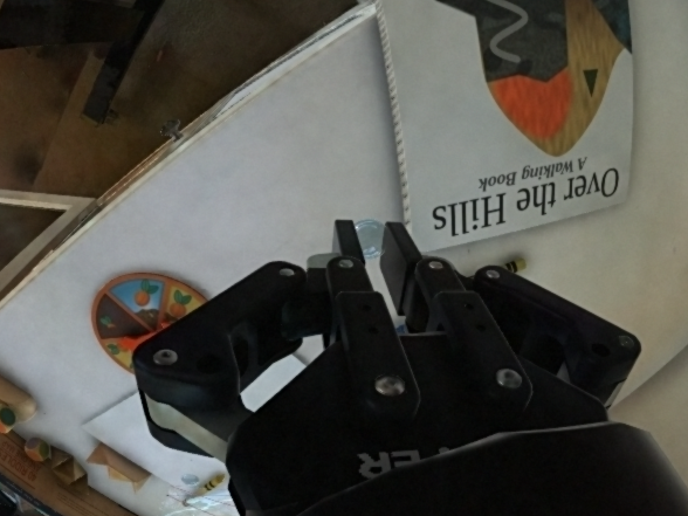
<question>At what distance from the camera does the book at x=544, y=145 appear?
a) 21.6 cm
b) 12.7 cm</question>
<answer>a)</answer>
<question>How much greater is the camera distance to pixel x=185, y=283 than to pixel x=419, y=442?
a) 8.4 cm
b) 17.4 cm</question>
<answer>b)</answer>
<question>Which is nearer to the camera, would you say: pixel x=114, y=231 or pixel x=5, y=494?
a) pixel x=5, y=494
b) pixel x=114, y=231</question>
<answer>b)</answer>
<question>Find the distance between pixel x=378, y=275 and the camera.
a) 2.6 cm
b) 26.1 cm
c) 12.1 cm
d) 5.6 cm</question>
<answer>b)</answer>
<question>So how far away from us is pixel x=77, y=200 in this picture?
a) 56.7 cm
b) 80.3 cm
c) 113.6 cm</question>
<answer>c)</answer>
<question>How far off is pixel x=186, y=74 from whoever took this picture?
a) 112.2 cm
b) 161.8 cm
c) 233.3 cm
d) 336.6 cm</question>
<answer>a)</answer>
